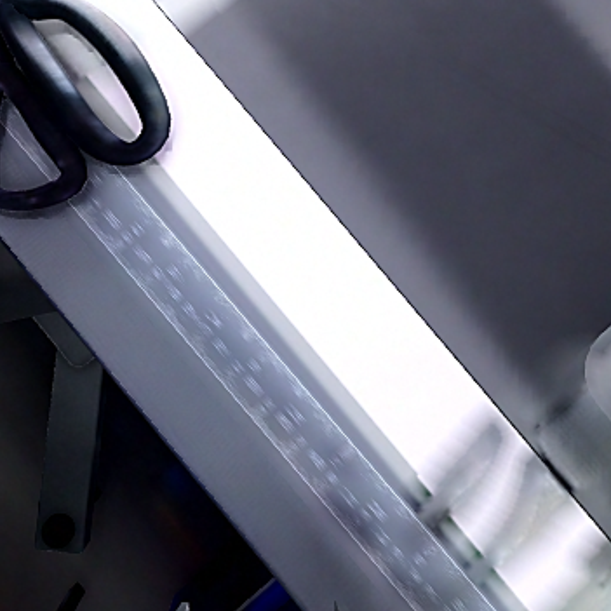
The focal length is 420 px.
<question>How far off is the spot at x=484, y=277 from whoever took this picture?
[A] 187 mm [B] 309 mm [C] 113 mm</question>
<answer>A</answer>
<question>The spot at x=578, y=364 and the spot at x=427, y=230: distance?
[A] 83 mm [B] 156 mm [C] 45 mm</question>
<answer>A</answer>
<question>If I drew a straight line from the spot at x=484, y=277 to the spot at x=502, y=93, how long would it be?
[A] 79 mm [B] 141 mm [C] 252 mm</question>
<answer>A</answer>
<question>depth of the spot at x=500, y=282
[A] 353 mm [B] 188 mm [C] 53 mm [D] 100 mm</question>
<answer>B</answer>
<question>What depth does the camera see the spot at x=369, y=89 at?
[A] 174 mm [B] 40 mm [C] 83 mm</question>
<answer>A</answer>
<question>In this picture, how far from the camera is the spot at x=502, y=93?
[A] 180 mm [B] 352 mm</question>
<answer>A</answer>
